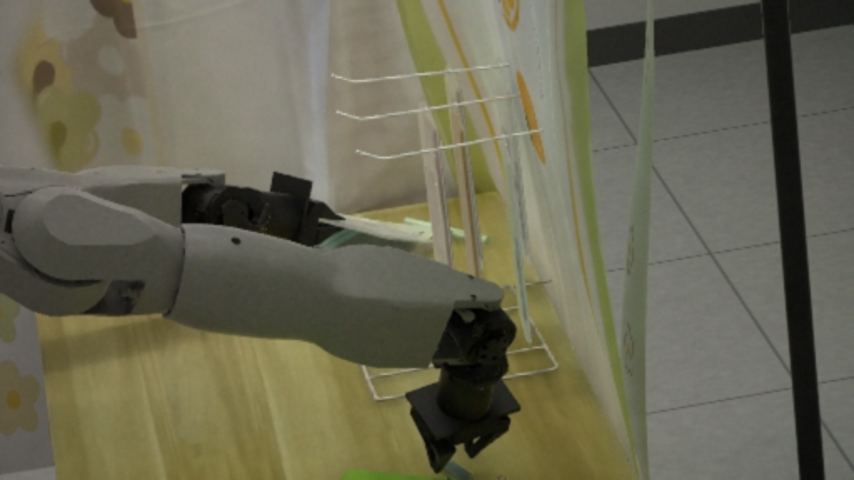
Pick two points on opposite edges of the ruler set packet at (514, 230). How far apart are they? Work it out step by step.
Physical size: about 24.0 cm
Endpoints: (502, 128), (527, 341)
Size in the image = sqrt((527 - 502)^2 + (341 - 128)^2) = 214 px
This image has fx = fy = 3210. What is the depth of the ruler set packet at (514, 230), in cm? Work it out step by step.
Depth = focal length * physical size / size in the image = 3210 * 24.0 / 214 = 360.0 cm
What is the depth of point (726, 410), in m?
5.173
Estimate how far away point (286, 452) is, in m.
3.509
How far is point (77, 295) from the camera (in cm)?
309.1
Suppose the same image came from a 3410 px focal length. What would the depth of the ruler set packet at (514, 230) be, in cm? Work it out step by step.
Depth = focal length * physical size / size in the image = 3410 * 24.0 / 214 = 382.4 cm
